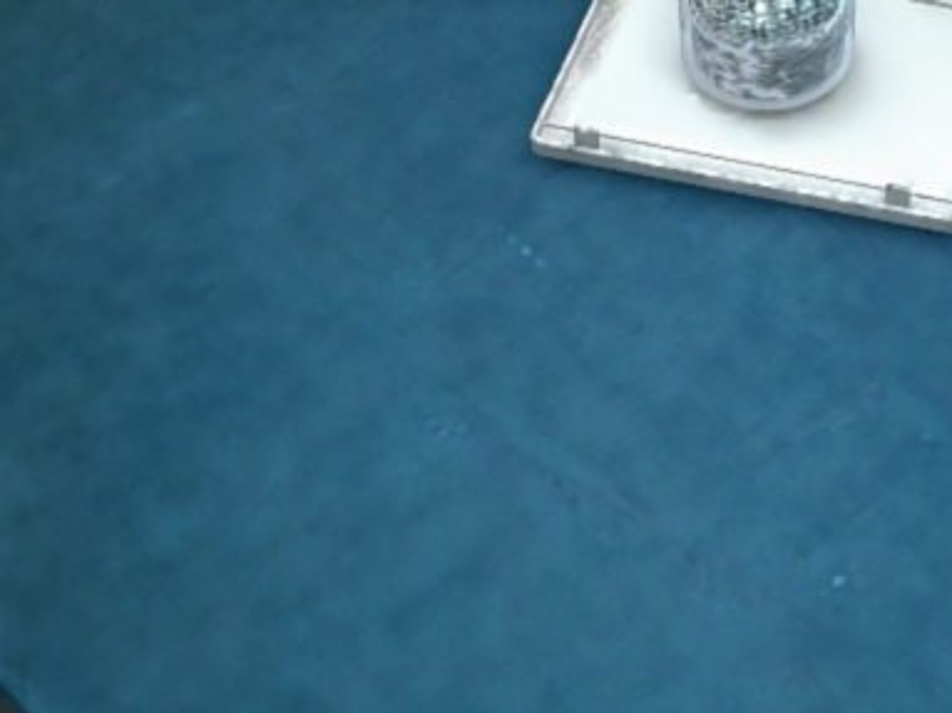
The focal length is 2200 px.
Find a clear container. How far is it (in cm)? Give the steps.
Pixel: (712, 63)
Edges: (681, 54), (852, 54)
Size in the image = 852 - 681 = 171 px
Physical size ~ 5.6 cm
Distance from the camera = focal length * physical size / size in the image = 2200 * 5.6 / 171 = 72.0 cm
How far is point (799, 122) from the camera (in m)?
0.71
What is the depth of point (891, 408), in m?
0.65
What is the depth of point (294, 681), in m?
0.60
